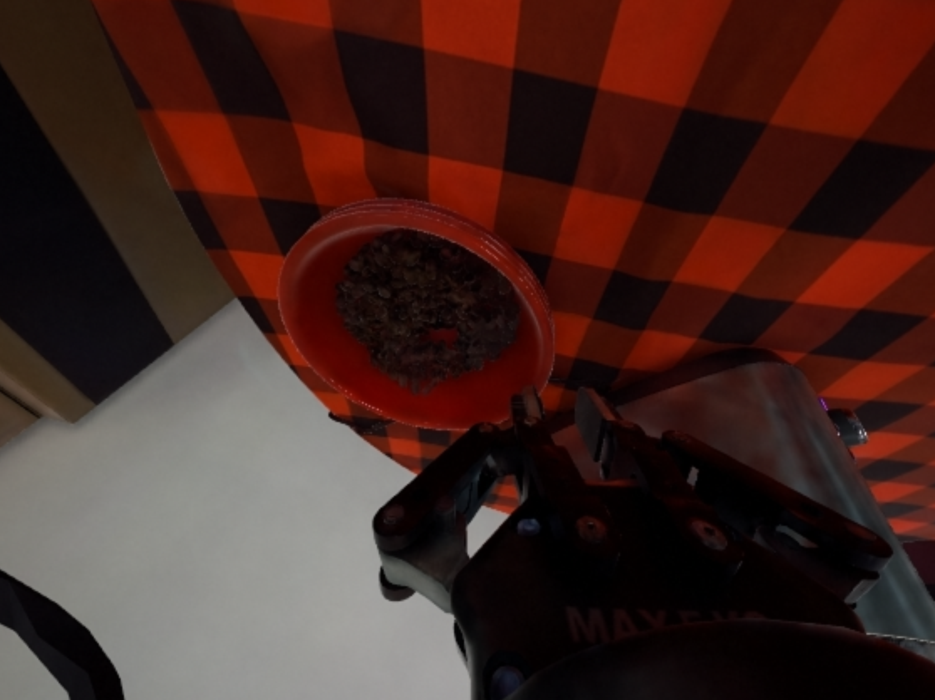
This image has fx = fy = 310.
From the end effector fingertips to the red bowl at (314, 252) it is 144 mm.
To point right at pixel (840, 335), I need to shift 203 mm right and 23 mm up.
For the TCP to aim directly at pixel (600, 36), the required in-plane correction is 10 mm right and 161 mm up.
Pointing the fingers straight at pixel (104, 17) calls for a shift of 218 mm left and 179 mm up.
Only counting the approach direction, pixel (104, 17) is forward of the fingertip plane by 41 mm.
